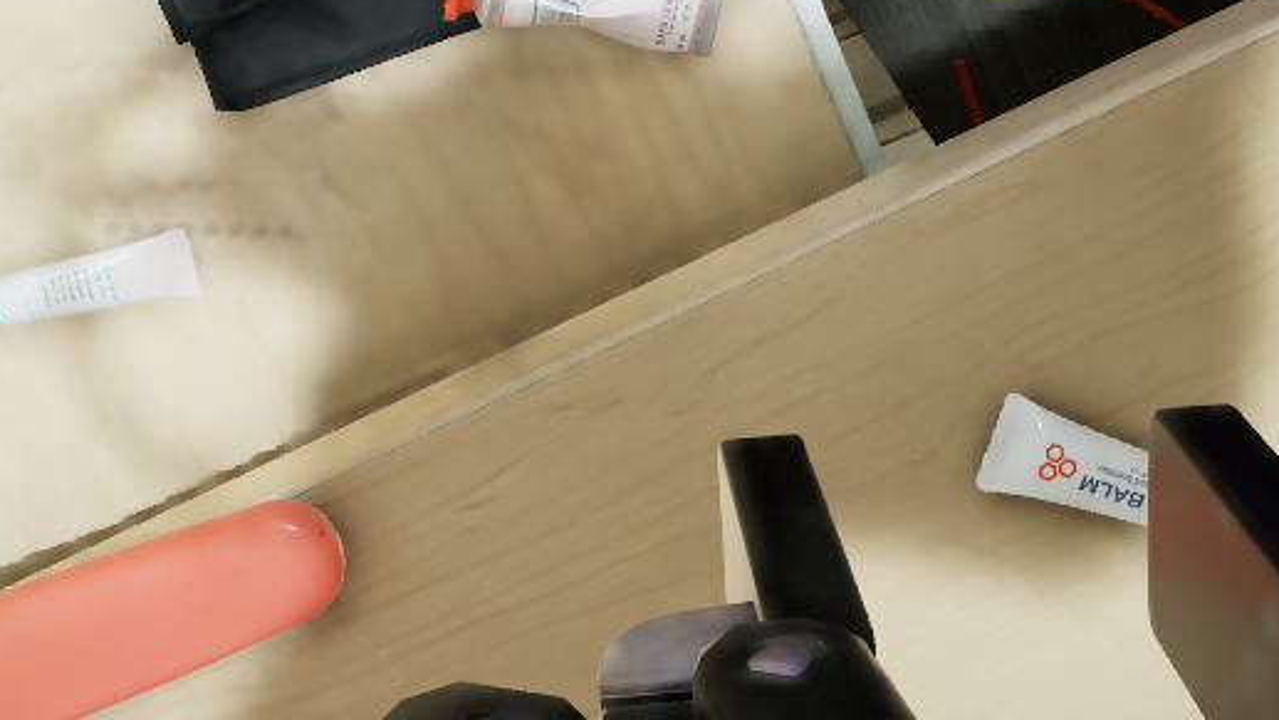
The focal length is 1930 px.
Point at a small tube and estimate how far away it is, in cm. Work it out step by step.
Location: (1032, 454)
Edge pixels: (1061, 504), (1078, 425)
Apparent span = √((1078 - 1061)² + (504 - 425)²) = 81 px
Actual span ≈ 2.3 cm
Distance = focal length × actual span / apparent span = 1930 × 2.3 / 81 = 54.8 cm
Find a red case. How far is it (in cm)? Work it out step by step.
Location: (196, 619)
Edge pixels: (104, 554), (153, 689)
Apparent span = √((153 - 104)² + (689 - 554)²) = 144 px
Actual span ≈ 4.1 cm
Distance = focal length × actual span / apparent span = 1930 × 4.1 / 144 = 55.0 cm
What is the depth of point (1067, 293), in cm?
54.1
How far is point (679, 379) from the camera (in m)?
0.541
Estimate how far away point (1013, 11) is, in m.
1.313
